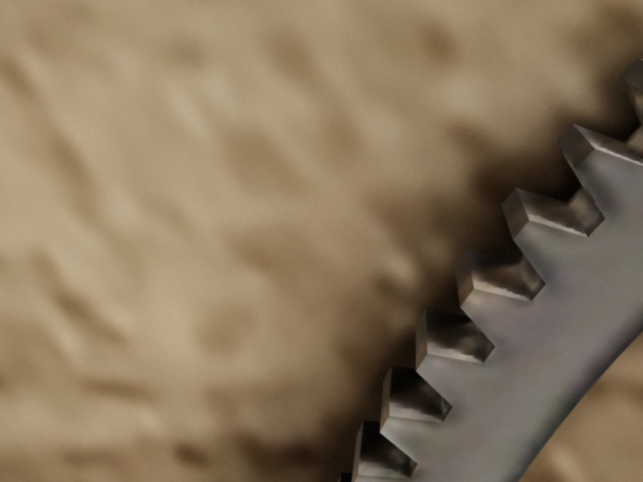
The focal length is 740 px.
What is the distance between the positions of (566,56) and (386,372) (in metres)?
0.04

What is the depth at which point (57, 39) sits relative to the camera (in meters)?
0.08

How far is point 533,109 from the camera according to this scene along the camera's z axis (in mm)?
72

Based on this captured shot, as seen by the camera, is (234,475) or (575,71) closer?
(575,71)

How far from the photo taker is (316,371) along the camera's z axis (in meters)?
0.09

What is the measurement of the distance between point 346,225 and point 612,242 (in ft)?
0.10

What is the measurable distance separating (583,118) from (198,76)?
0.127 ft

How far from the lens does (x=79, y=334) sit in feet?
0.28

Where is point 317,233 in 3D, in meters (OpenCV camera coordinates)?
(0.000, -0.001, 0.081)

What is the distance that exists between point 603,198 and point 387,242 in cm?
2.6

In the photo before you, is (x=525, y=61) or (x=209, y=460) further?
(x=209, y=460)

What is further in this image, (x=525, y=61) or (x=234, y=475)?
(x=234, y=475)

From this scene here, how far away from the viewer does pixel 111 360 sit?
0.09 meters

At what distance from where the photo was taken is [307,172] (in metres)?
0.08

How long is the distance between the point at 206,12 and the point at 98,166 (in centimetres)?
2.1

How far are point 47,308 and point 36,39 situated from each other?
0.100 feet

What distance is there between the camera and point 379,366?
8.6cm

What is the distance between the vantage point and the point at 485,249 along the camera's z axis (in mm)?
80

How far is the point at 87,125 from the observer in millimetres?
79

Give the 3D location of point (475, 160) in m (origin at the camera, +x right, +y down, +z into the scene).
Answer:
(0.016, -0.008, 0.075)

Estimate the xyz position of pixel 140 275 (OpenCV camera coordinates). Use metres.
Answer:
(-0.021, 0.004, 0.084)
